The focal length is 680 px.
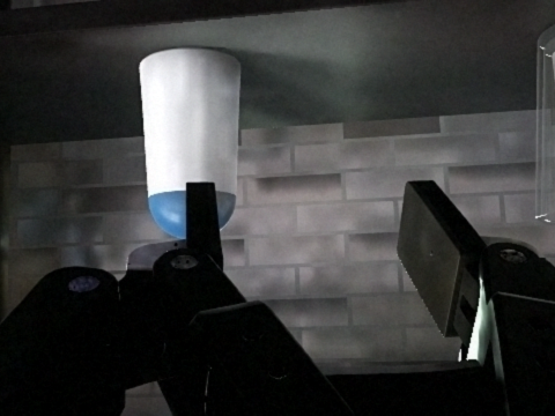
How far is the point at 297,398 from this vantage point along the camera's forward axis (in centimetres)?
8.4

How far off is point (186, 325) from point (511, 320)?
0.049 meters

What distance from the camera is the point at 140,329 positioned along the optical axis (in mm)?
117

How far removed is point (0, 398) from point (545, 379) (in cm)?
7.2

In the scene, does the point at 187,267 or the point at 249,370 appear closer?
the point at 249,370

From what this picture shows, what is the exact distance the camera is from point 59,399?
0.100 m

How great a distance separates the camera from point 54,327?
102 mm

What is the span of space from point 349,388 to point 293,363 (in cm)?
1.2

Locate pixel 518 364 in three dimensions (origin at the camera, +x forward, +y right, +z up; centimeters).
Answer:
(9.4, 3.3, -2.1)

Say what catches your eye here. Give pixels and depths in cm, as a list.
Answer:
- white shaker (202, 119): 21.4 cm

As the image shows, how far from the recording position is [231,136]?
22.2 centimetres

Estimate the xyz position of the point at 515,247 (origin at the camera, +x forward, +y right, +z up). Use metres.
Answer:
(0.134, 0.046, -0.008)

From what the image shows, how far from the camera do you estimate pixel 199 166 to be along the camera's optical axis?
0.212 meters

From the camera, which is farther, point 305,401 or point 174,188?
point 174,188

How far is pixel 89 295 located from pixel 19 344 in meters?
0.015

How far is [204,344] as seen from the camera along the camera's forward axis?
0.098m

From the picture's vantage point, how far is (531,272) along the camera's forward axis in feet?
0.413

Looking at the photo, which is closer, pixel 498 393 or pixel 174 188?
pixel 498 393
